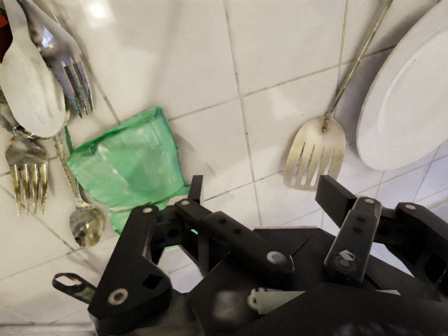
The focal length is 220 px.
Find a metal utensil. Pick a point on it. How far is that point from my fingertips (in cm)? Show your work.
Where the fingertips would meet: pixel (258, 179), depth ≈ 17.6 cm
Metal utensil: pixel (54, 53), depth ≈ 13.0 cm
Ahead = object depth − fingertip depth = 13.0 − 17.6 = -4.6 cm
Right of the fingertips ≈ -12.8 cm
Down from the fingertips ≈ -7.7 cm
Total distance = √(ahead² + right² + down²) = √((-4.6)² + (-12.8)² + (-7.7)²) = 15.6 cm
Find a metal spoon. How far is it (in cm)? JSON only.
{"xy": [93, 220], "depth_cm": 22.9}
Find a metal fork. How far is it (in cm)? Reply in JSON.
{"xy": [30, 152], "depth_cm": 17.6}
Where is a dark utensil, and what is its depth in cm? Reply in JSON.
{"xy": [77, 291], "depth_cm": 22.9}
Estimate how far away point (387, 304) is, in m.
0.042
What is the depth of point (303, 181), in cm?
30.8
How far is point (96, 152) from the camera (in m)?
0.169
